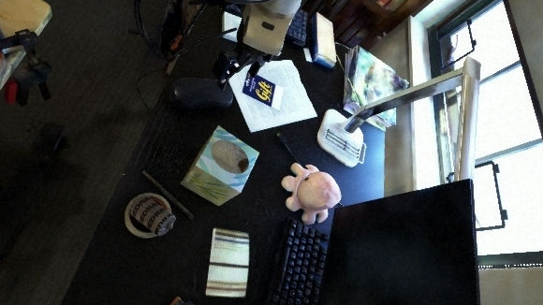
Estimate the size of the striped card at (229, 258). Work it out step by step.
True span ≈ 14.9 cm
Opposite edges: (225, 296), (232, 230)
Apparent span = √((232 - 225)² + (296 - 230)²) = 66 px
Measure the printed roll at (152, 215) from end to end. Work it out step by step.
True span ≈ 9.4 cm
Opposite edges: (133, 201), (170, 229)
Apparent span = √((170 - 133)² + (229 - 201)²) = 46 px
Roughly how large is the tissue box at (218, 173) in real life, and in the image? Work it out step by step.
True span ≈ 16.7 cm
Opposite edges: (204, 198), (239, 139)
Apparent span = √((239 - 204)² + (198 - 139)²) = 69 px
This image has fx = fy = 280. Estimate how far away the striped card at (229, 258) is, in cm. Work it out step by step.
Distance from the camera = focal length × true span / apparent span = 280 × 14.9 / 66 = 63.2 cm
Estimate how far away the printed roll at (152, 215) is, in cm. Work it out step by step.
Distance from the camera = focal length × true span / apparent span = 280 × 9.4 / 46 = 57.2 cm
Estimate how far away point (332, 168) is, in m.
0.914
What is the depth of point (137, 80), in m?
1.507
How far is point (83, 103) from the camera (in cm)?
134.8
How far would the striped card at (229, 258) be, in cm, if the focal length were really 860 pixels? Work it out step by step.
Distance from the camera = focal length × true span / apparent span = 860 × 14.9 / 66 = 194.2 cm
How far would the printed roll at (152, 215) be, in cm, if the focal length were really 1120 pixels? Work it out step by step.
Distance from the camera = focal length × true span / apparent span = 1120 × 9.4 / 46 = 228.9 cm
